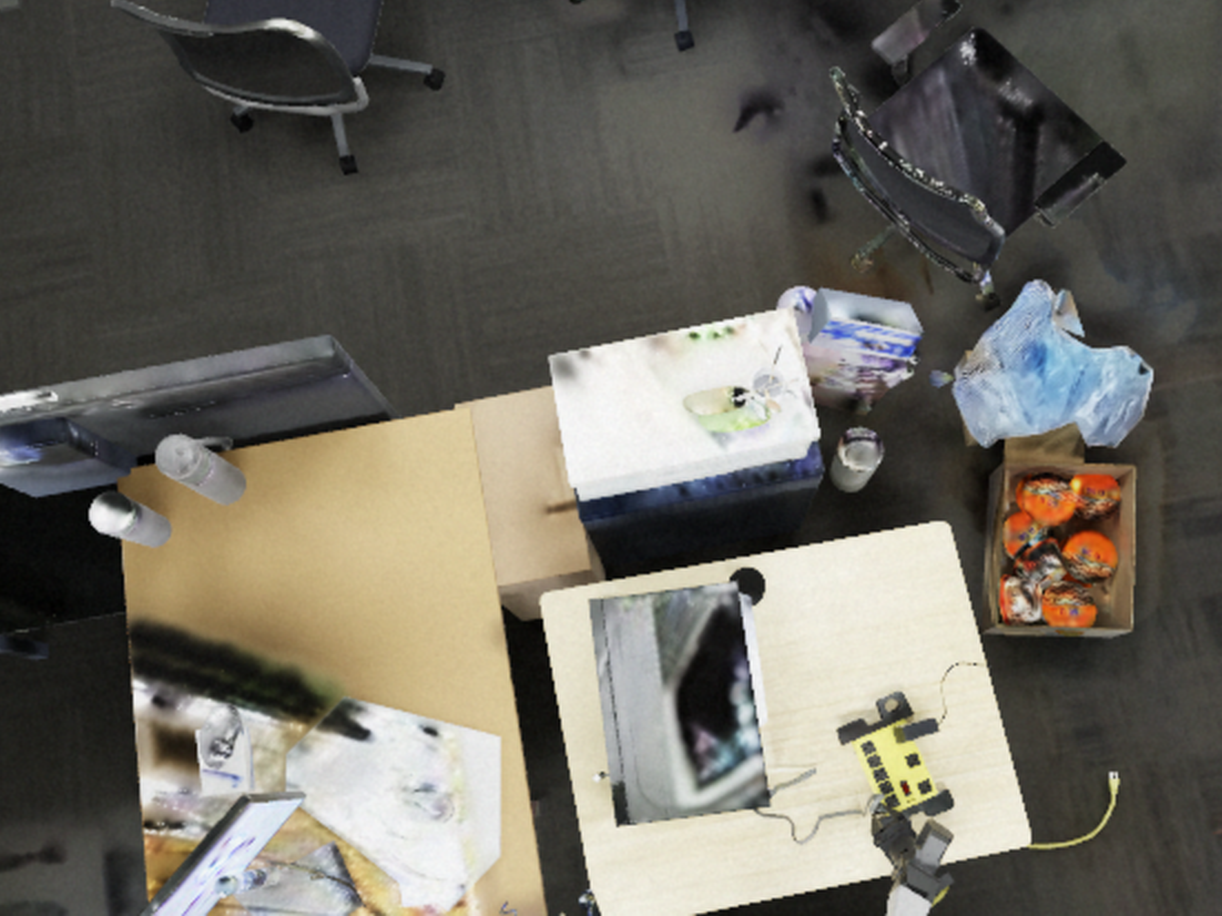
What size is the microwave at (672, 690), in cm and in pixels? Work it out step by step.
True size ≈ 43.1 cm
Opposite edges: (661, 590), (688, 818)
Size in pixels = sqrt((688 - 661)^2 + (818 - 590)^2) = 230 px
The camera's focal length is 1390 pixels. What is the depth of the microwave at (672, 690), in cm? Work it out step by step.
Distance from the camera = focal length * true size / size in pixels = 1390 * 43.1 / 230 = 260.5 cm
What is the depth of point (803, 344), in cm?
358.4
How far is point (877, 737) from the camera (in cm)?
286.1
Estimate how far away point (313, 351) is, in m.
2.856
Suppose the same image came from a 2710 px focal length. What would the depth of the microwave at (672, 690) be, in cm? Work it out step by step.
Distance from the camera = focal length * true size / size in pixels = 2710 * 43.1 / 230 = 507.8 cm
